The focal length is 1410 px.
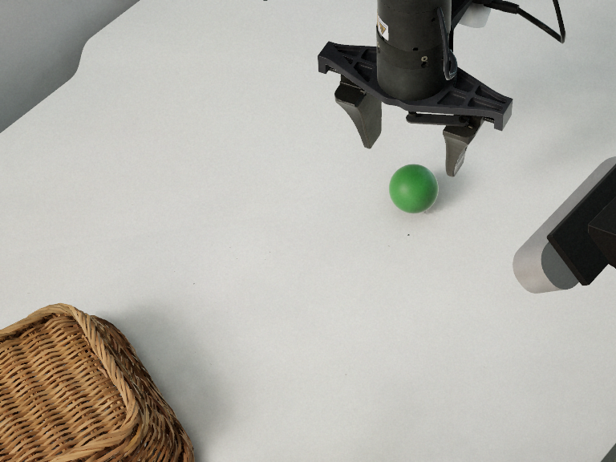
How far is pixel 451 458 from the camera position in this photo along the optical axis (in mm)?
1083

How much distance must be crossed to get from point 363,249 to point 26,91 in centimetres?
44.5

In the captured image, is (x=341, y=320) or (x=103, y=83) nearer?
(x=341, y=320)

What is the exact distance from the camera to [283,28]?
4.729 feet

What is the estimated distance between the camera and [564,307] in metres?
1.167

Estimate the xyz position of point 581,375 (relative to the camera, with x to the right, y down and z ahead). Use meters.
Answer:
(0.218, 0.115, 1.121)

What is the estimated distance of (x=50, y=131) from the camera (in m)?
1.375

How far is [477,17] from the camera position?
1.153m

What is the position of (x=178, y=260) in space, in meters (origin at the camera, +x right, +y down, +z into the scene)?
(-0.115, 0.026, 1.247)

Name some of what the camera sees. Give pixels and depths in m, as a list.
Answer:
- green ball (415, 194): 1.222 m

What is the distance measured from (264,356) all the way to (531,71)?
0.410m

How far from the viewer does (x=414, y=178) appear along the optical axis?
1.223 meters

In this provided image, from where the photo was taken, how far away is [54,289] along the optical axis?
1240 mm

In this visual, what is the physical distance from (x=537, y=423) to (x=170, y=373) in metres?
0.303

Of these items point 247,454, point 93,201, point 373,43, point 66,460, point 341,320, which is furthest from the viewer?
point 373,43

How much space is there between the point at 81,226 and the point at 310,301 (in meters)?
0.236

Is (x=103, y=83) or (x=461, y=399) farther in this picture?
(x=103, y=83)

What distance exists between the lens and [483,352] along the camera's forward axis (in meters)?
1.146
